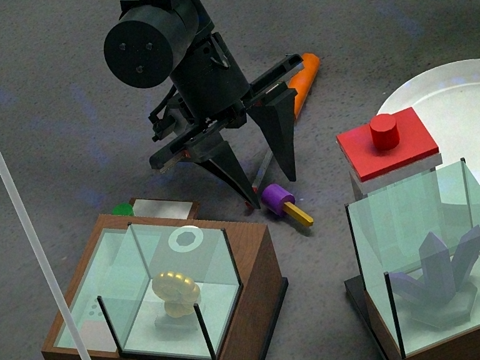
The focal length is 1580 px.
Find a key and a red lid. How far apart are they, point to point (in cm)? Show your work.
Key: at (274, 193), depth: about 141.8 cm
Red lid: at (399, 145), depth: about 120.4 cm
Offset in the image plane: about 9.8 cm
Depth offset = 141.8 - 120.4 = 21.4 cm
Distance = sqrt(offset in the image plane^2 + depth offset^2) = sqrt(9.8^2 + 21.4^2) = 23.5 cm
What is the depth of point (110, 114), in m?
1.575
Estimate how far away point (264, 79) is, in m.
1.413
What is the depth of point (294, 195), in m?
1.443
